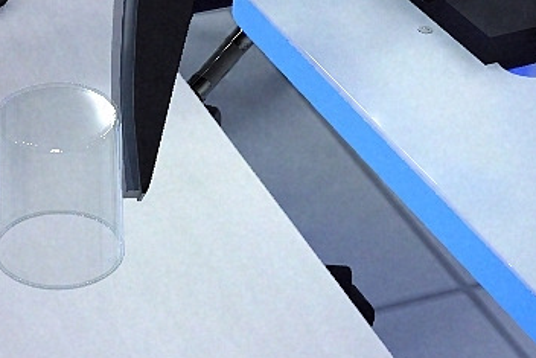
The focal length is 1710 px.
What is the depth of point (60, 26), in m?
0.61
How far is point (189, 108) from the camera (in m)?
0.57
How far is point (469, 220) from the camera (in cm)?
54.7
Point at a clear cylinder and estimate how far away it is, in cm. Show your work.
Pixel: (86, 232)
Opposite edges: (58, 82), (58, 290)
Size in the image = 290 - 82 = 208 px
Actual size: about 3.2 cm
Depth = focal length * actual size / size in the image = 1710 * 3.2 / 208 = 26.3 cm
